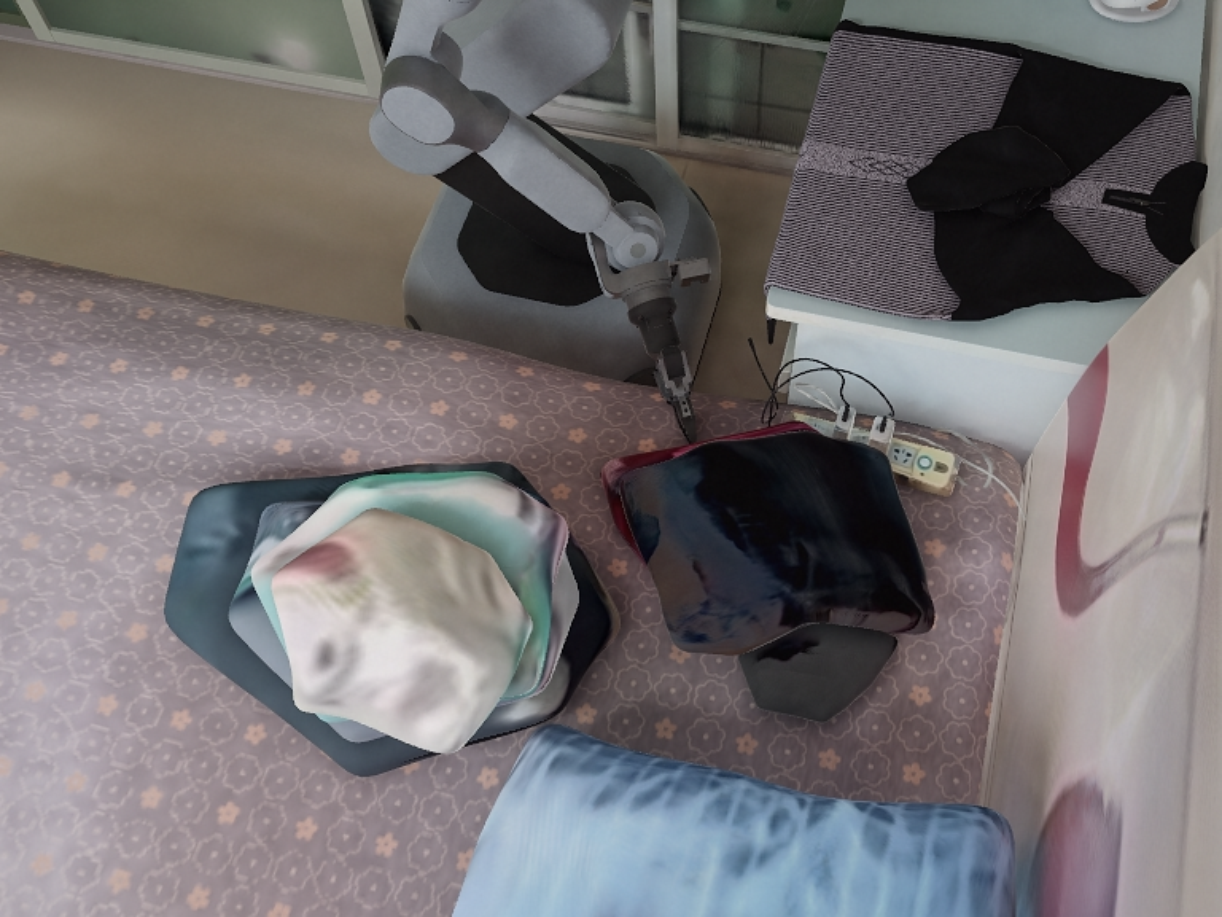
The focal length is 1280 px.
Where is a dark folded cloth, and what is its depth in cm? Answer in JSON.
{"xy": [750, 530], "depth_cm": 157.9}
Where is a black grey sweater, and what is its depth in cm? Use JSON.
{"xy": [914, 206], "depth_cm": 166.9}
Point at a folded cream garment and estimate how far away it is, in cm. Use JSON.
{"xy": [428, 651], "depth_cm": 135.6}
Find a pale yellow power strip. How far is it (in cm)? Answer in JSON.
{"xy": [910, 464], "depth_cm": 168.1}
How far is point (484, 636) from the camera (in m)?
1.373
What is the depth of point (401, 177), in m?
2.663
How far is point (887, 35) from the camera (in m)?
1.820
